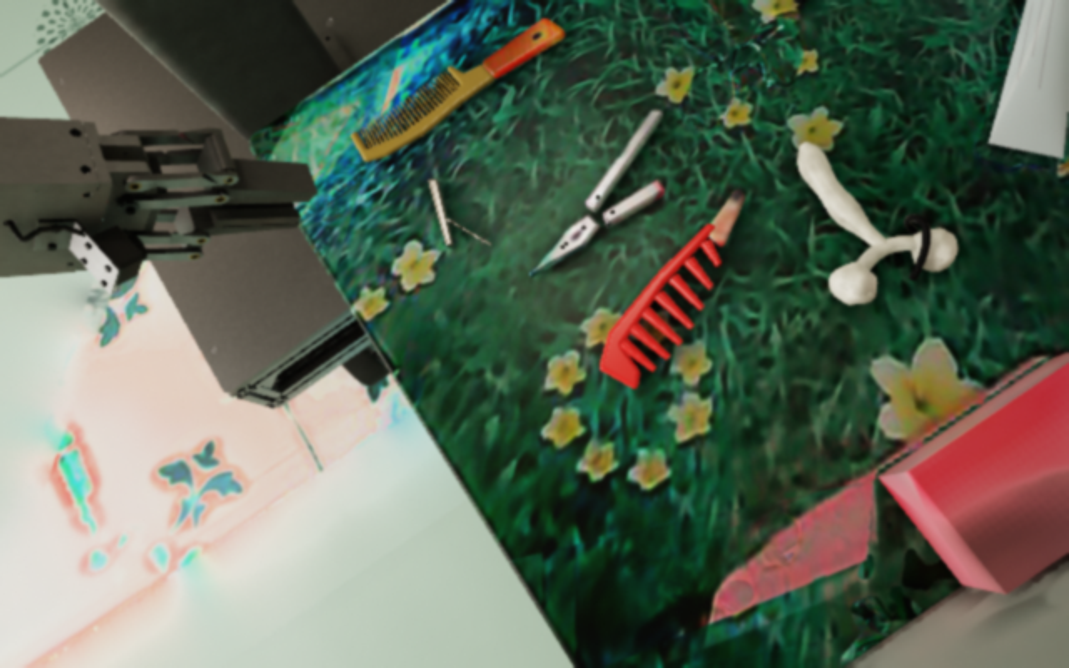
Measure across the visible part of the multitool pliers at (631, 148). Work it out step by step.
Real size ≈ 9.7 cm
Opposite edges: (589, 208), (659, 110)
Size in the image = √((659 − 589)² + (208 − 110)²) = 120 px
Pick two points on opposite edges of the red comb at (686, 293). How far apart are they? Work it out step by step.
Real size ≈ 4.3 cm
Opposite edges: (659, 271), (703, 307)
Size in the image = √((703 − 659)² + (307 − 271)²) = 57 px
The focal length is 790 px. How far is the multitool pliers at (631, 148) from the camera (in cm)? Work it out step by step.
Depth = focal length × real size ÷ size in the image = 790 × 9.7 ÷ 120 = 63.9 cm
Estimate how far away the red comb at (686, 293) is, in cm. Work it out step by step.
Depth = focal length × real size ÷ size in the image = 790 × 4.3 ÷ 57 = 59.6 cm
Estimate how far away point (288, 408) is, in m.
1.417
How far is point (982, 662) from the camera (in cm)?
40.7
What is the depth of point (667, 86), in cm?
64.2
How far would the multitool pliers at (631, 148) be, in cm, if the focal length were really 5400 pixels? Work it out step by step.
Depth = focal length × real size ÷ size in the image = 5400 × 9.7 ÷ 120 = 436.5 cm
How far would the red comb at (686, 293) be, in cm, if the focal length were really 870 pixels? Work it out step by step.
Depth = focal length × real size ÷ size in the image = 870 × 4.3 ÷ 57 = 65.6 cm
